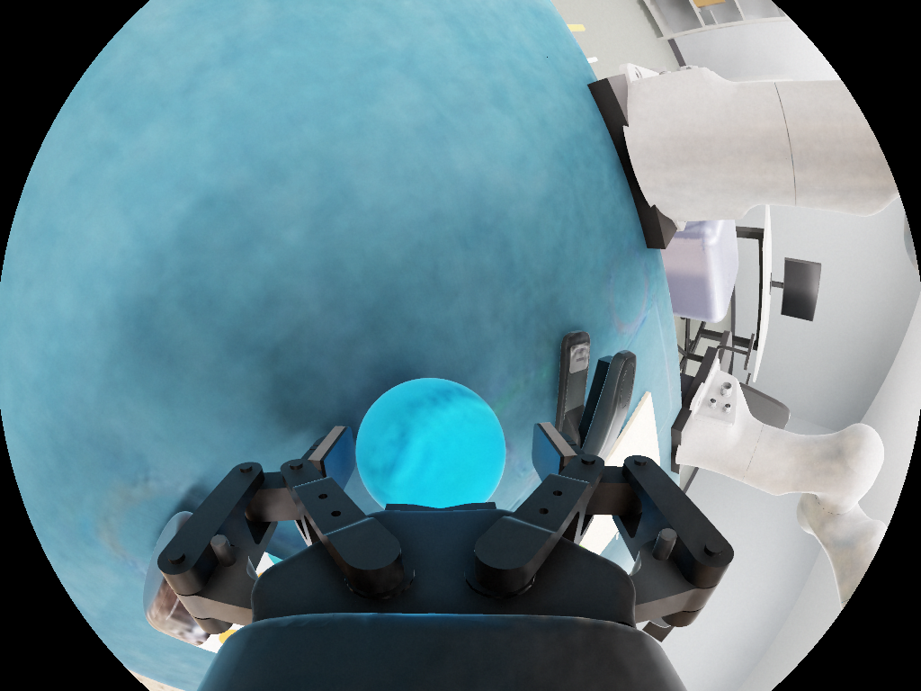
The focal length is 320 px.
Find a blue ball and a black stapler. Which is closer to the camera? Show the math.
Blue ball: at (447, 422), depth ≈ 11.4 cm
Black stapler: at (589, 431), depth ≈ 21.2 cm
Compare the depths: 11.4 < 21.2
Closer: blue ball
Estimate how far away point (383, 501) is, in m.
0.11
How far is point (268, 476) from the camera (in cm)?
9.4
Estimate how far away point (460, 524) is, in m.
0.07
